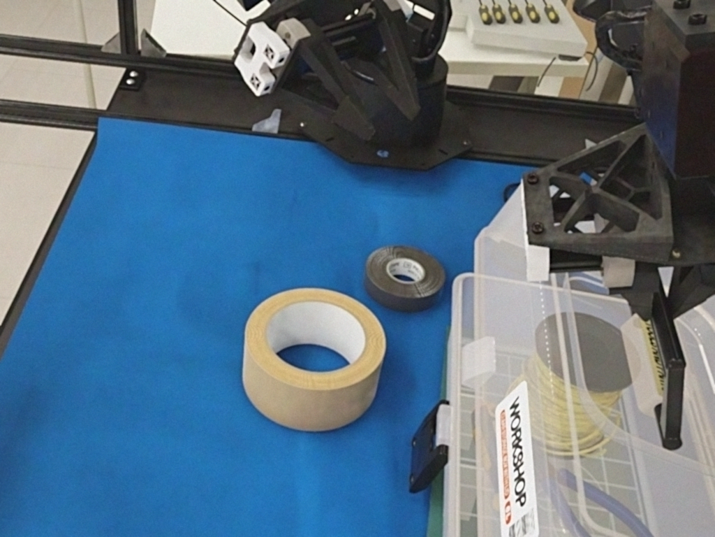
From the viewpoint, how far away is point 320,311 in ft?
2.144

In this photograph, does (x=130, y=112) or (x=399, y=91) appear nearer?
(x=399, y=91)

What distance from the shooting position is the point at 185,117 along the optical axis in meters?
0.937

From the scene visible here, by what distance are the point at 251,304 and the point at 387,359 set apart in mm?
133

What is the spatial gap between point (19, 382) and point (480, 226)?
47.9 centimetres

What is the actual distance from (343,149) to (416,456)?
0.408 m

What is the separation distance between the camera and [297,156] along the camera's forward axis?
88.9 centimetres

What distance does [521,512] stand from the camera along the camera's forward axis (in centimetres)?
38.9

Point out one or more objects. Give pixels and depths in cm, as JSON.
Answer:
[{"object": "beige masking tape roll", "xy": [274, 331], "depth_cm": 64.3}, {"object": "electrical tape roll", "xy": [397, 292], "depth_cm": 71.5}]

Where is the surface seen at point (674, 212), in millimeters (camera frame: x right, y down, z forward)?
(145, -26, 360)

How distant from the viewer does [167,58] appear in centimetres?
99.9

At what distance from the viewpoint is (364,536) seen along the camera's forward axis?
546 millimetres

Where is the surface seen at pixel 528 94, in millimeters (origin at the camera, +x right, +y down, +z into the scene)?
(231, -235, 1059)

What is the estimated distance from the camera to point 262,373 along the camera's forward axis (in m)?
0.587

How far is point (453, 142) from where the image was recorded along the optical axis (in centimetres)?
91.1

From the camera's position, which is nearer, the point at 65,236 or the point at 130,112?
the point at 65,236

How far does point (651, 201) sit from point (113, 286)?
19.36 inches
